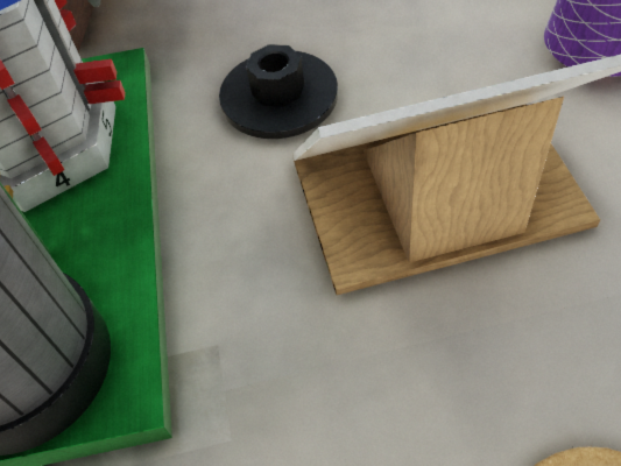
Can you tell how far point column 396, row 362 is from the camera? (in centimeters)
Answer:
30.4
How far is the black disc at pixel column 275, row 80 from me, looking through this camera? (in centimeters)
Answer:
38.3
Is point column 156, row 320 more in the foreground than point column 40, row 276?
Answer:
Nope
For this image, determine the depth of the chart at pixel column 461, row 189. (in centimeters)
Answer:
29.0
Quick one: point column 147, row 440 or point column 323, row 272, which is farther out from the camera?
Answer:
point column 323, row 272
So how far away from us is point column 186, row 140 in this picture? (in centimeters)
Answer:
39.8
